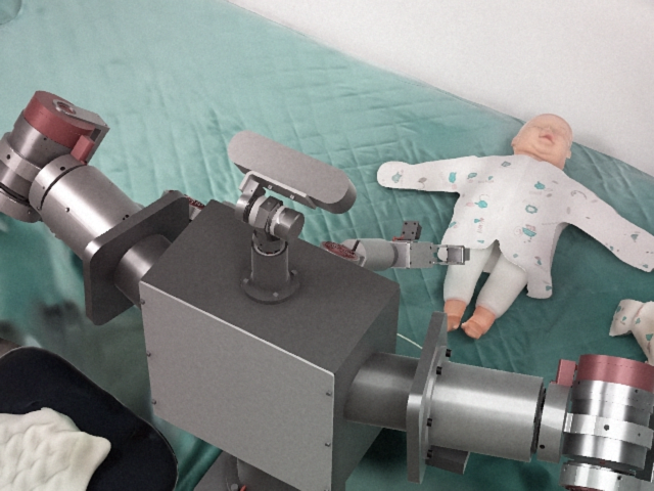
From the camera, how far is the baby doll near (492, 215)? Measure in meters. Answer in a sentence. Answer: I'd say 2.7 m.
point (260, 282) further than 4 m from cam
Return a boolean. Answer: false
Distance of point (522, 369) relative to the baby doll near (492, 215)? Measure in meters. Answer in a sentence. Answer: It comes to 0.3 m.
Calculate the distance from point (221, 485) to point (260, 282). Measure in meters. Tell me briefly. Answer: About 0.4 m apart.
